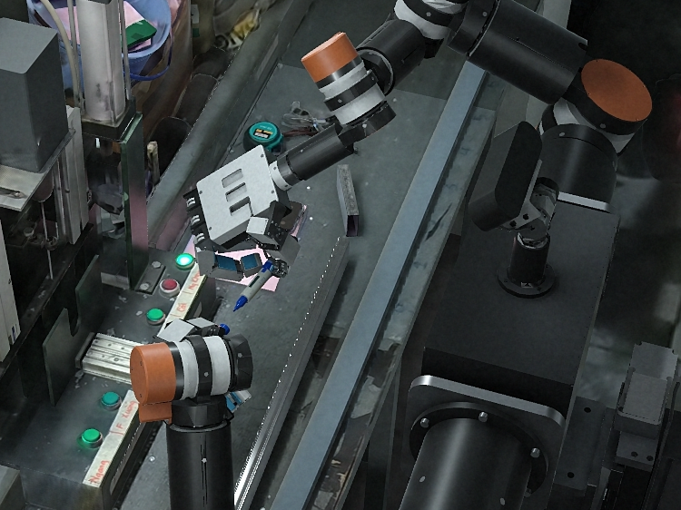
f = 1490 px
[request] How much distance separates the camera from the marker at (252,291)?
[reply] 2.09 metres
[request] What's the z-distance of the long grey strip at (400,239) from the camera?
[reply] 2.43 metres
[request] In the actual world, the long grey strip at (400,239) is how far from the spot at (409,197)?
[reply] 0.10 metres
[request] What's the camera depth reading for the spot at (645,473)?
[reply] 1.91 metres
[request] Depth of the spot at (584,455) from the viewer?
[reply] 2.00 metres
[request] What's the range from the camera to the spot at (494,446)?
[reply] 1.71 metres
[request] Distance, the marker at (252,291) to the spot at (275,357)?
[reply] 0.20 metres
